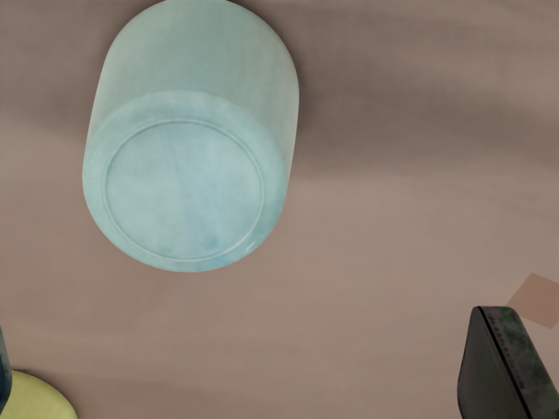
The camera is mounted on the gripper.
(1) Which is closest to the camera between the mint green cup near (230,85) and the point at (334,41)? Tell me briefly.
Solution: Looks like the mint green cup near (230,85).
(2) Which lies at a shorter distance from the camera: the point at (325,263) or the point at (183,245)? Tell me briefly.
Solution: It's the point at (183,245).
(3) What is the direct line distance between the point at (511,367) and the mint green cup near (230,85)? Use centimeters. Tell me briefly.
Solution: 11.2 centimetres or so.
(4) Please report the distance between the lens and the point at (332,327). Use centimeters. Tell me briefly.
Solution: The camera is 31.2 centimetres from the point at (332,327).
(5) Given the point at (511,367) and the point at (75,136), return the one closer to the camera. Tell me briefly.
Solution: It's the point at (511,367).
